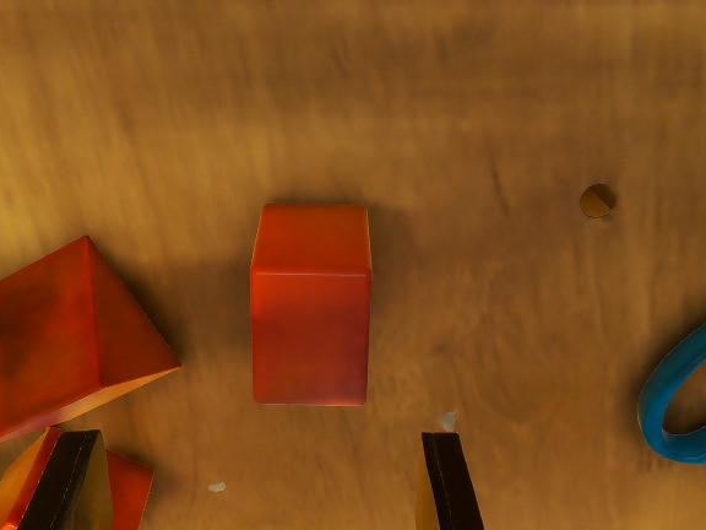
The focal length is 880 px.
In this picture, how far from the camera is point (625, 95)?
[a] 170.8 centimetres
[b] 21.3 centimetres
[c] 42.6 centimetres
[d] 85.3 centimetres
b
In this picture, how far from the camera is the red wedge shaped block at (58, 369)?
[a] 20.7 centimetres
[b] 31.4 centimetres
a
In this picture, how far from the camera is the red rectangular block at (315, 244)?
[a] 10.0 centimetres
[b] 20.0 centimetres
b
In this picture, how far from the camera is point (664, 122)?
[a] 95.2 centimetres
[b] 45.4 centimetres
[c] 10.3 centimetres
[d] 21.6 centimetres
d
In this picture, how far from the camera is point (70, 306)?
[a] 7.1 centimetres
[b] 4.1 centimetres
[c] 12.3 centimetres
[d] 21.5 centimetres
d
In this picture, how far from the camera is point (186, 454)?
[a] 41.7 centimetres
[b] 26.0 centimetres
b
